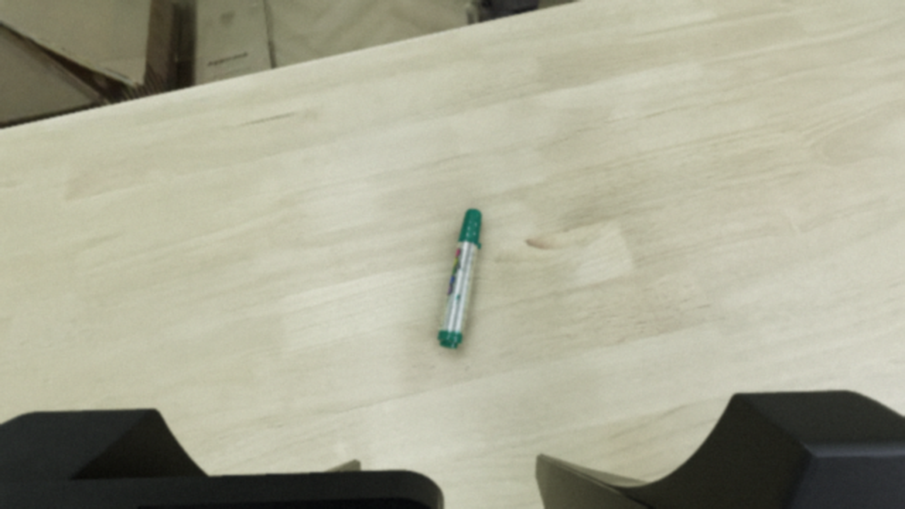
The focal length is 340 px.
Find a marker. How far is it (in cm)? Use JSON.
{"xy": [458, 283], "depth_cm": 26.5}
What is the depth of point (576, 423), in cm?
24.5
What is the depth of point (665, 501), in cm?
6.4
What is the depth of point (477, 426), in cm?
24.8
